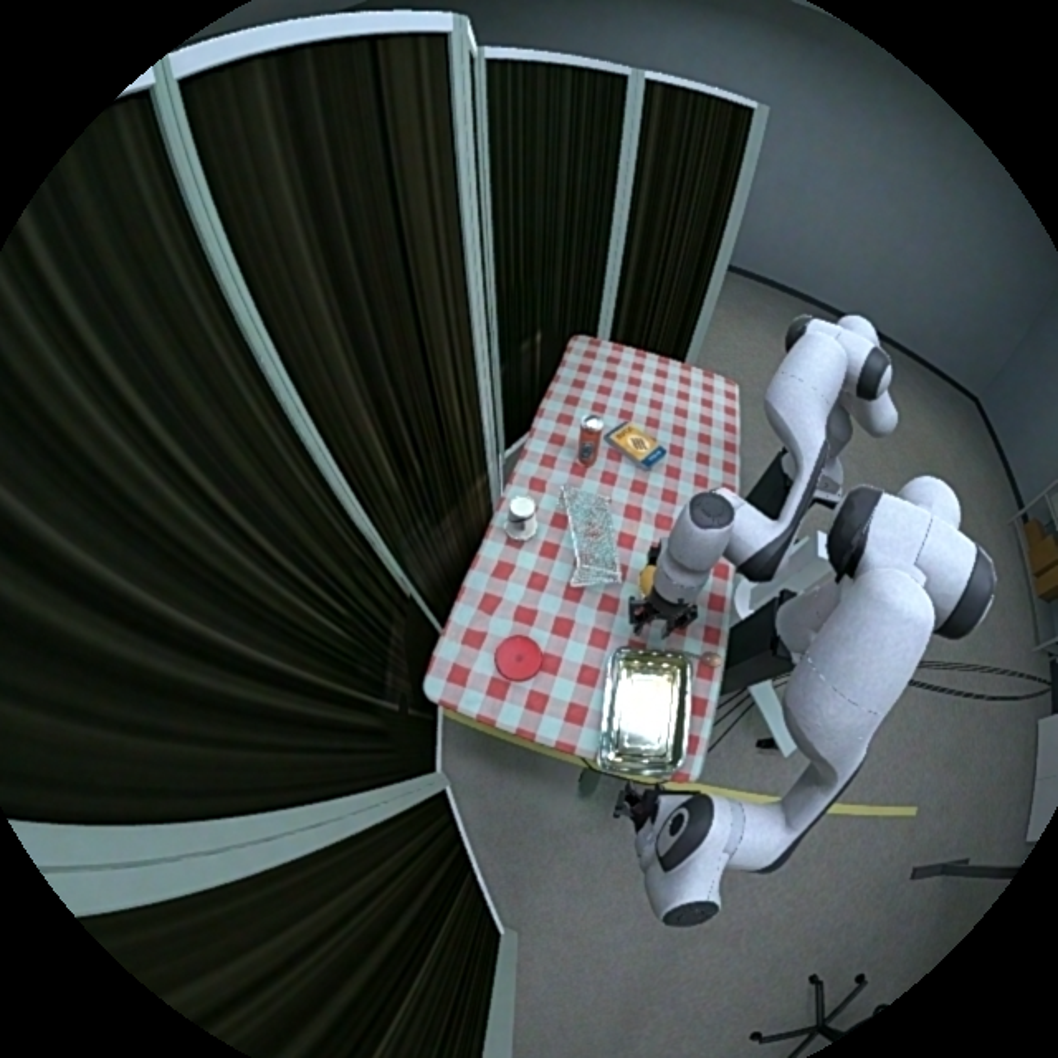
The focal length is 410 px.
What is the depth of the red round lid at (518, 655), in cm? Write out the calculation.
Real size ~ 9.9 cm
Edges: (518, 634), (518, 682)
Size in the image = 682 - 634 = 48 px
Distance = focal length * real size / size in the image = 410 * 9.9 / 48 = 84.6 cm
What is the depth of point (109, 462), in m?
0.190
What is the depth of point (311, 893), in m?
0.310
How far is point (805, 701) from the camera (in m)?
0.287
